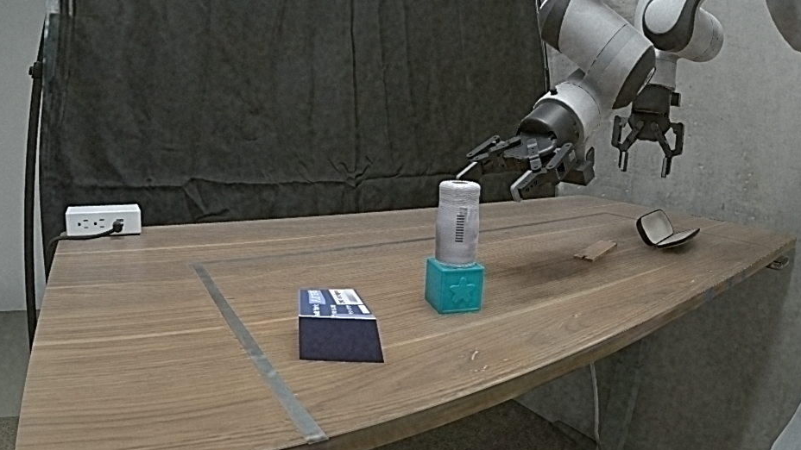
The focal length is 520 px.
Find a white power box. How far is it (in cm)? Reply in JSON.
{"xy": [95, 221], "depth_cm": 82.0}
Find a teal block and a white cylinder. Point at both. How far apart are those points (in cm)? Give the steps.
Teal block: at (468, 290), depth ≈ 58.6 cm
White cylinder: at (450, 238), depth ≈ 58.3 cm
Offset in the image plane ≈ 6.6 cm
Depth offset = 58.6 - 58.3 = 0.3 cm
Distance = √(offset in the image plane² + depth offset²) = √(6.6² + 0.3²) = 6.6 cm
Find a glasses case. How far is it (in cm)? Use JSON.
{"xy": [649, 222], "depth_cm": 98.5}
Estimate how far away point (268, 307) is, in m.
0.58
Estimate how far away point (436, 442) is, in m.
1.61
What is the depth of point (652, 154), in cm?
139.3
